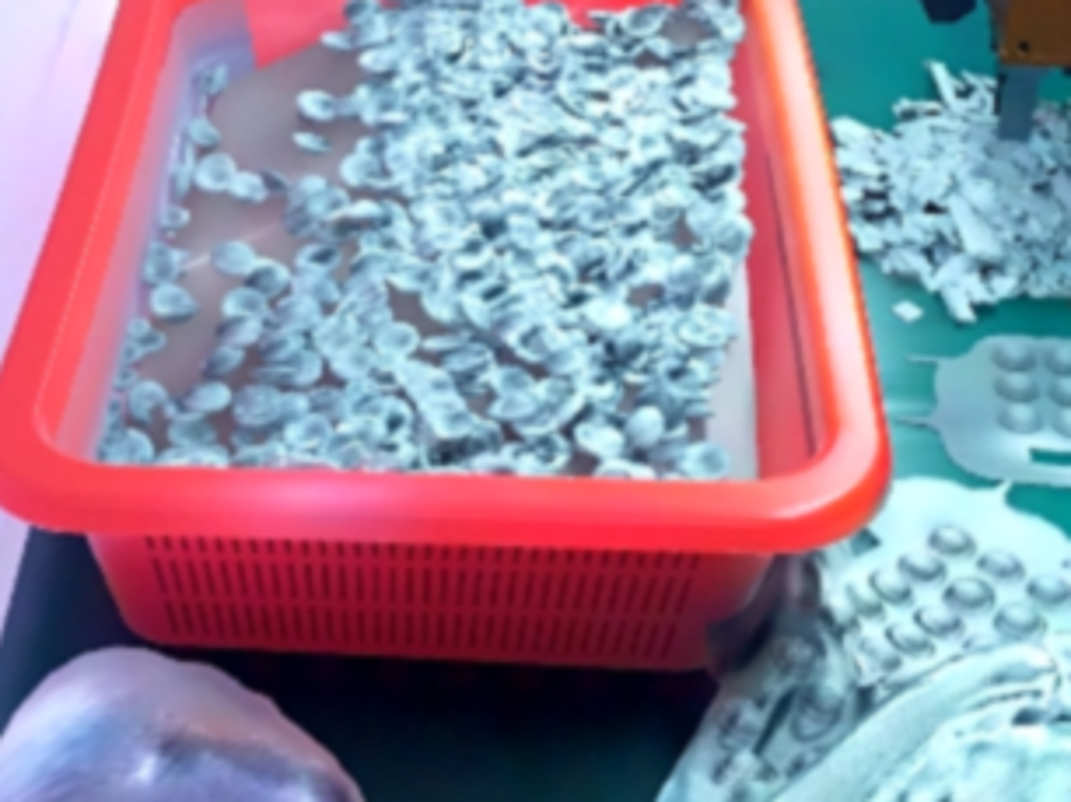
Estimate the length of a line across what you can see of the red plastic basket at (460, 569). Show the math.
True span ≈ 33.3 cm
Edges: (24, 299), (863, 306)
Span in the image = sqrt((863 - 24)^2 + (306 - 299)^2) = 839 px
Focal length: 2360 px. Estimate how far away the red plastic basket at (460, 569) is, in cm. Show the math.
Distance from the camera = focal length * true span / span in the image = 2360 * 33.3 / 839 = 93.7 cm
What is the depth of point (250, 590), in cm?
91.8
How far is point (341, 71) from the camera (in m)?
1.169
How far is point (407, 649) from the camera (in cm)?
94.4
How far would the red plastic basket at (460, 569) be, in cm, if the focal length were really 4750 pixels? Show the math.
Distance from the camera = focal length * true span / span in the image = 4750 * 33.3 / 839 = 188.5 cm
